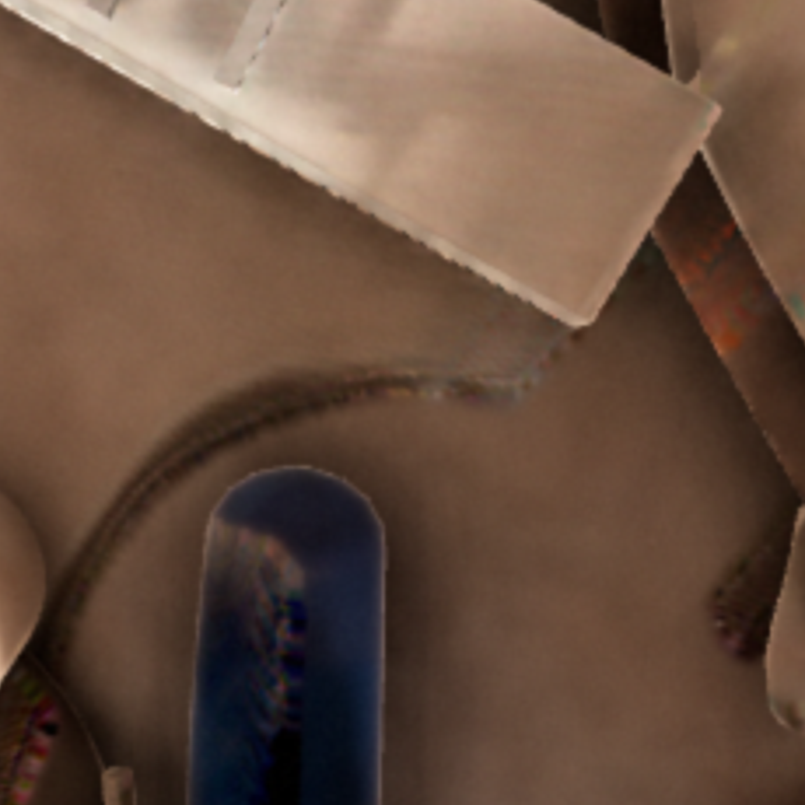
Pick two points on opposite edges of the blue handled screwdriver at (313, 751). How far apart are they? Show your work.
True size ≈ 2.2 cm
Edges: (189, 749), (381, 753)
Apparent size = sqrt((381 - 189)^2 + (753 - 749)^2) = 192 px
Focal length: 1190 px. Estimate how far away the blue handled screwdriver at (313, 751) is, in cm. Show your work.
Distance = focal length * true size / apparent size = 1190 * 2.2 / 192 = 13.6 cm
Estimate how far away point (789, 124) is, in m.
0.104
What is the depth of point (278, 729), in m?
0.128
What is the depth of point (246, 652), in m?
0.130
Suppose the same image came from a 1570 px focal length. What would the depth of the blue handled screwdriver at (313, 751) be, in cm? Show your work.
Distance = focal length * true size / apparent size = 1570 * 2.2 / 192 = 18.0 cm
